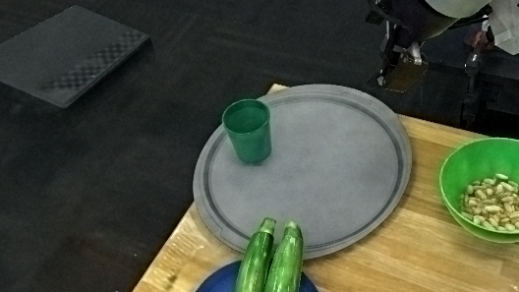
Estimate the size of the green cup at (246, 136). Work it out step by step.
True size: about 10.0 cm
Edge pixels: (245, 99), (248, 162)
Size in the image = sqrt((248 - 245)^2 + (162 - 99)^2) = 63 px
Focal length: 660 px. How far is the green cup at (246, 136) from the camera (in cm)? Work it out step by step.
Distance from the camera = focal length * true size / size in the image = 660 * 10.0 / 63 = 104.8 cm
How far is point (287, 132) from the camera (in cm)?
108.4
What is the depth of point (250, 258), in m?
0.874
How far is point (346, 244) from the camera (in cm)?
90.8
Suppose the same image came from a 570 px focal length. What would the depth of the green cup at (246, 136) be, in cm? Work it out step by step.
Distance from the camera = focal length * true size / size in the image = 570 * 10.0 / 63 = 90.5 cm
